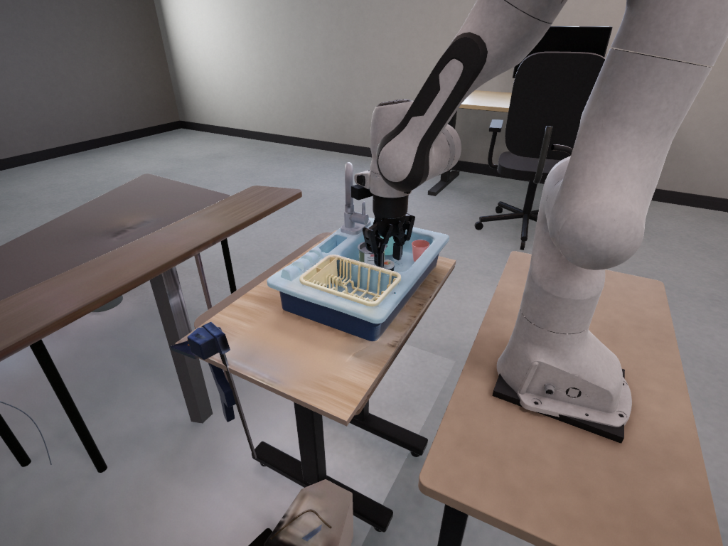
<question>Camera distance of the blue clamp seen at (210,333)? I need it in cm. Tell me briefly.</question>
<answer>I'd say 73.0 cm.</answer>
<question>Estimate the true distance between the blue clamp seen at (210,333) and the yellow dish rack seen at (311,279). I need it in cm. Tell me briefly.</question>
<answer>It's about 22.4 cm.</answer>
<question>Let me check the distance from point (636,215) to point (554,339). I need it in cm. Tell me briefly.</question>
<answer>Around 24.7 cm.</answer>
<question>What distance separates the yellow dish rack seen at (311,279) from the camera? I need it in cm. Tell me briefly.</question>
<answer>That's 85.0 cm.</answer>
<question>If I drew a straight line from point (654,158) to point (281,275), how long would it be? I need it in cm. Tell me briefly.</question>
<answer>About 65.1 cm.</answer>
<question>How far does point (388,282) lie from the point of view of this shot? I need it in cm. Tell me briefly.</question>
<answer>Point (388,282) sits about 88.6 cm away.</answer>
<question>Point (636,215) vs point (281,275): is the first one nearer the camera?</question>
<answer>yes</answer>
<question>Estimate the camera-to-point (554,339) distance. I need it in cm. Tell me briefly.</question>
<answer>66.1 cm or so.</answer>
